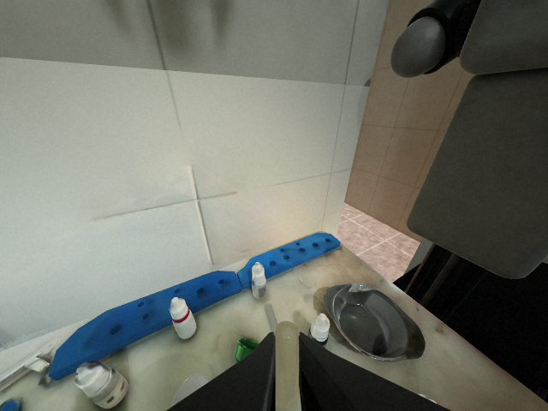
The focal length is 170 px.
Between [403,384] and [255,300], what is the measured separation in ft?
0.63

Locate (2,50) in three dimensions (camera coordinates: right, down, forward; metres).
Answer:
(-0.256, -0.146, 0.164)

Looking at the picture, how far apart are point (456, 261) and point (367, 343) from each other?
36.8cm

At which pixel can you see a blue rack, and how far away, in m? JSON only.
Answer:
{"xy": [145, 321], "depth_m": 0.226}

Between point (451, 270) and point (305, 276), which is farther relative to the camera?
point (451, 270)

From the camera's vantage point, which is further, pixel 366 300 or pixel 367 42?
pixel 367 42

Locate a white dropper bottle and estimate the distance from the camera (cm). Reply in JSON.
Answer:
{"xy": [188, 330], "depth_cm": 21.6}

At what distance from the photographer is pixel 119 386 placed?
17.1 centimetres

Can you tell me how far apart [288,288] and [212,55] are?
1.181 ft

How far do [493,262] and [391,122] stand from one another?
1.67m

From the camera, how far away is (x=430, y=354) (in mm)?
209

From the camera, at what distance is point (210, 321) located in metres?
0.24

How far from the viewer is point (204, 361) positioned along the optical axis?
20.3 cm

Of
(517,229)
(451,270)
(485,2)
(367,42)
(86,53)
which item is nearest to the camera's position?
(86,53)

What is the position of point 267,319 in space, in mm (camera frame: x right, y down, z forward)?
(-9, 159, 243)

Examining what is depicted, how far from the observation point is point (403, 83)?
1408mm

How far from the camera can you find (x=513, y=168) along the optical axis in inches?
9.36

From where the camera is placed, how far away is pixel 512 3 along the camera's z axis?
0.640ft

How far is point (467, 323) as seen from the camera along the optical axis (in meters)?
0.98

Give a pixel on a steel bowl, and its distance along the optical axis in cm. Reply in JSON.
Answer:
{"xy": [390, 328], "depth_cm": 22.8}
